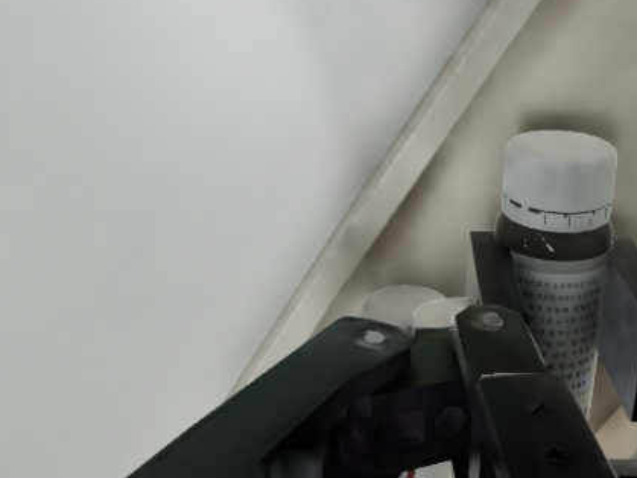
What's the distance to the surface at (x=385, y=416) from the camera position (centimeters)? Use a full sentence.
In camera coordinates, the surface at (x=385, y=416) has a depth of 11.9 centimeters.

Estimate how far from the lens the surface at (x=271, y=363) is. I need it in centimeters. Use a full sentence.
In this image, the depth of the surface at (x=271, y=363) is roughly 18.0 centimeters.

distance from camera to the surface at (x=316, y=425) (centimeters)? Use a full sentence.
From the lens, the surface at (x=316, y=425) is about 10.6 centimeters away.

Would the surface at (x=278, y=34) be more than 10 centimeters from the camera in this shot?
Yes.

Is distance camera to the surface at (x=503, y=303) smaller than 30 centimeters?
Yes.

